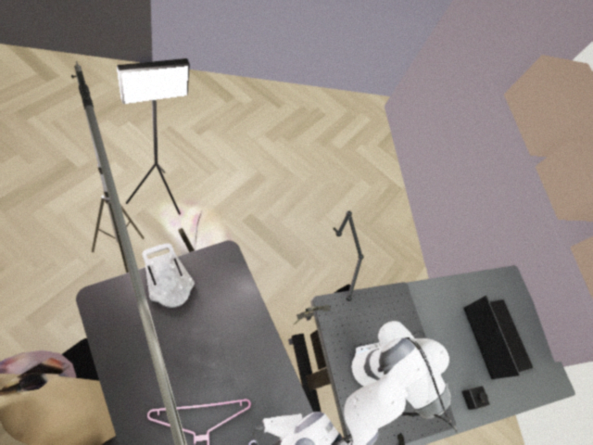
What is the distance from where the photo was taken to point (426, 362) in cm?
110.4

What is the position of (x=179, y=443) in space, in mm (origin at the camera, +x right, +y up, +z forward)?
(-248, -468, 878)

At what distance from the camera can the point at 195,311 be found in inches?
68.82

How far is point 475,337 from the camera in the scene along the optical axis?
1.970 metres

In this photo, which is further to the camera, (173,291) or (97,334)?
(173,291)

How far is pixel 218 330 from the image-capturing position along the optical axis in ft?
5.705

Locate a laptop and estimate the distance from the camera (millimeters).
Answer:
(495, 341), 1809 millimeters

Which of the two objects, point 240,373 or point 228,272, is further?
point 228,272

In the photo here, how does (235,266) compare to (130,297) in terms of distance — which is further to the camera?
(235,266)

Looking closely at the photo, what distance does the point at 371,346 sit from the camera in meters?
1.713

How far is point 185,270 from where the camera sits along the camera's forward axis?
1795 mm

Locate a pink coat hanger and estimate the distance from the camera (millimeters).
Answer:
(208,437), 1548 millimeters

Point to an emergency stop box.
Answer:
[479, 399]

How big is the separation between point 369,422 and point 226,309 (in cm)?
86.2

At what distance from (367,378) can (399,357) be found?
0.611 meters

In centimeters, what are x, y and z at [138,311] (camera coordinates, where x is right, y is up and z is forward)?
(-64.2, -36.3, 168.6)

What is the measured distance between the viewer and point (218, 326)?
1.746 m

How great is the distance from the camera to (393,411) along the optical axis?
3.484ft

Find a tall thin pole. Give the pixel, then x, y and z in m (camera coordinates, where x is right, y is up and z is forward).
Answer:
(117, 206), at (-0.466, 0.042, 1.079)

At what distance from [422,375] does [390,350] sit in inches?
3.96

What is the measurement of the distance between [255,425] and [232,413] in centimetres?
10.2
